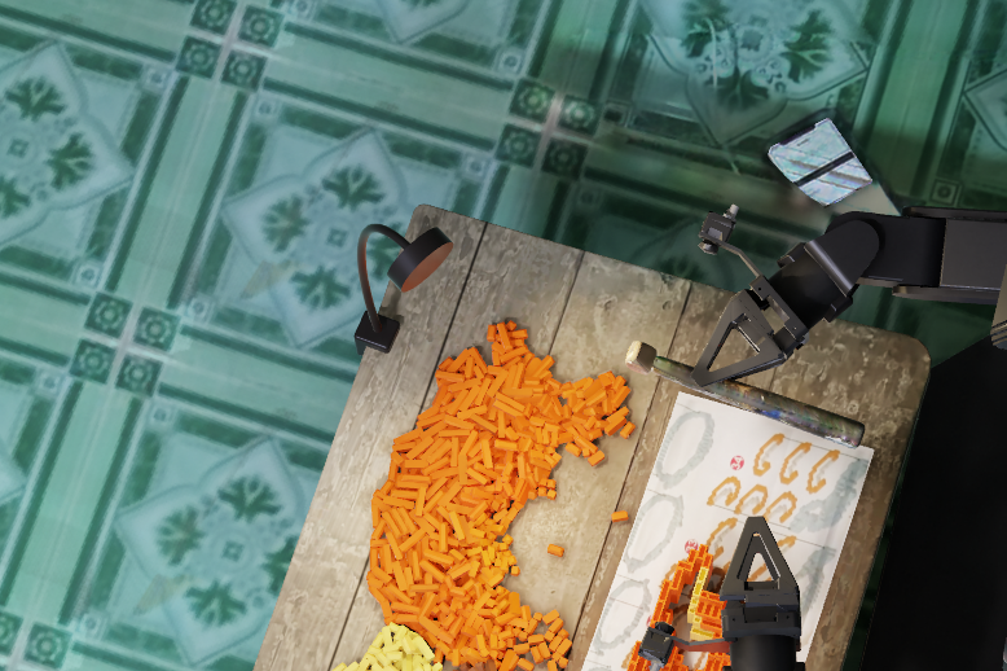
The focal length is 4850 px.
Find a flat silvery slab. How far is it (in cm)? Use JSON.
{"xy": [832, 176], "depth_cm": 480.1}
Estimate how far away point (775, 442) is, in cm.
436.5
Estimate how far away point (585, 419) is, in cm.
437.4
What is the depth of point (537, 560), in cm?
434.4
